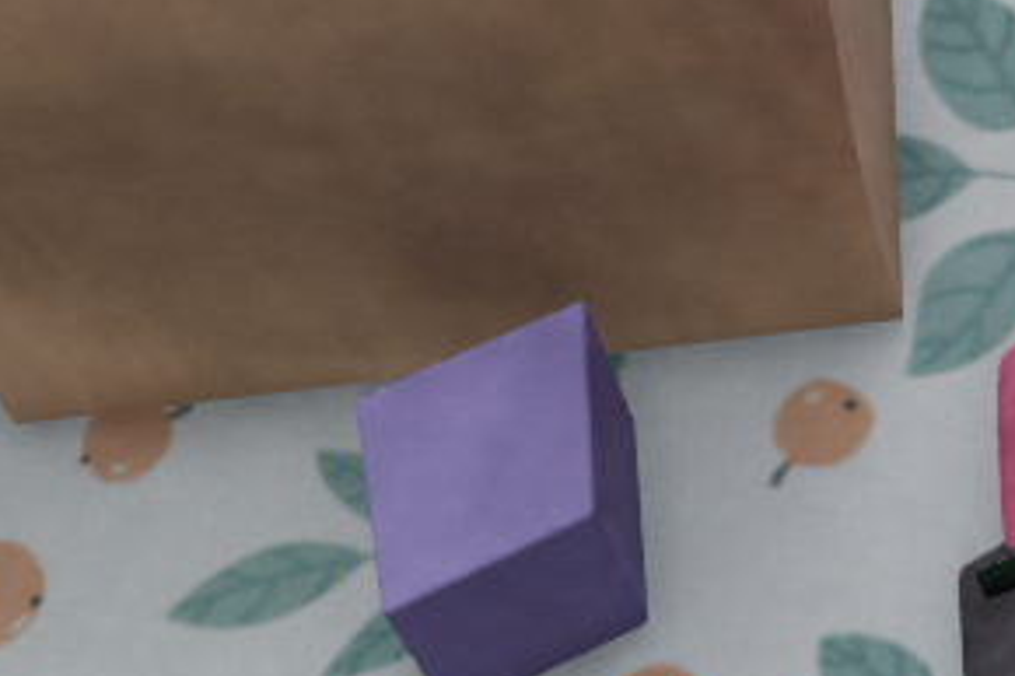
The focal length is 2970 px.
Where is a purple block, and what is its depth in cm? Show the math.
Location: (554, 534)
Edges: (442, 361), (572, 657)
Span in pixels = √((572 - 442)² + (657 - 361)²) = 323 px
Physical span ≈ 6.8 cm
Distance from the camera = focal length × physical span / span in pixels = 2970 × 6.8 / 323 = 62.5 cm
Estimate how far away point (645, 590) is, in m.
0.635
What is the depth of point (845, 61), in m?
0.605
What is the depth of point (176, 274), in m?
0.636
